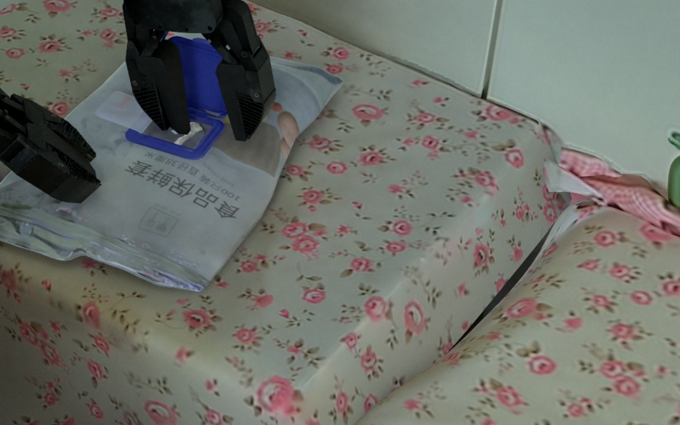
the pink checked cloth at (601, 180) observed depth:
146 cm
the point at (305, 68) observed depth:
144 cm
the point at (194, 46) observed depth:
139 cm
the point at (502, 57) observed depth:
147 cm
the point at (457, 58) observed depth:
150 cm
